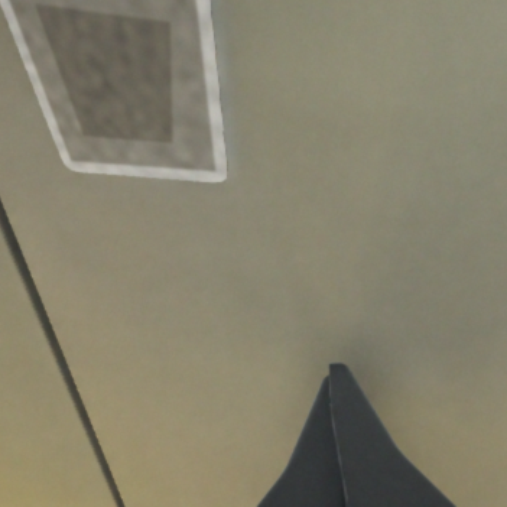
> In 3D, how far are the fingertips from the spot at pixel x=51, y=148? Use millimetres.
Around 68 mm, I'd say.
> In 3D, how far are the fingertips from the spot at pixel x=215, y=318? Use millimetres.
Around 27 mm, I'd say.
